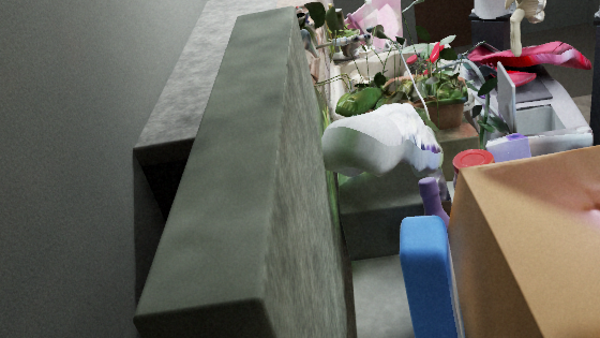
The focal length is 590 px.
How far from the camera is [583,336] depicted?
2.964ft

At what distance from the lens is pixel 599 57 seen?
7.253 feet

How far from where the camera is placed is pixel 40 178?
3.899ft

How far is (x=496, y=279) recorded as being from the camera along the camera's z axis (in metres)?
1.133

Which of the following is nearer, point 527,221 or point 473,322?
point 527,221

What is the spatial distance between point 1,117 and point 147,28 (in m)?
0.884

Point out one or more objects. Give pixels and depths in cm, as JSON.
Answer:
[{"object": "green potted plant", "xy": [443, 90], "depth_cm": 186.1}]

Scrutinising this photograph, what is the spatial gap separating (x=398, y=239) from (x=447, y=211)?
0.162m

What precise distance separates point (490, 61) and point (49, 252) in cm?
168.0

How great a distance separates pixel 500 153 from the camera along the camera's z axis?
175.3 centimetres

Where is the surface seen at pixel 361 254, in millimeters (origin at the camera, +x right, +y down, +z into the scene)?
(178, 246, 1672)

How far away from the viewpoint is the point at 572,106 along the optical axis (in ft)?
6.597

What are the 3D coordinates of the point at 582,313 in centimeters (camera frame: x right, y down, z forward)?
(46.9, 24.0, 93.9)

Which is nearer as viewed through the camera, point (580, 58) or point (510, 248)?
point (510, 248)

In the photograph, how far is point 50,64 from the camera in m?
1.305

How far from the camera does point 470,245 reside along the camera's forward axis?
128.9 cm

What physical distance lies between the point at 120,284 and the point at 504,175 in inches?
36.87

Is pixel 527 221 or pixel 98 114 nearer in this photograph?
pixel 527 221
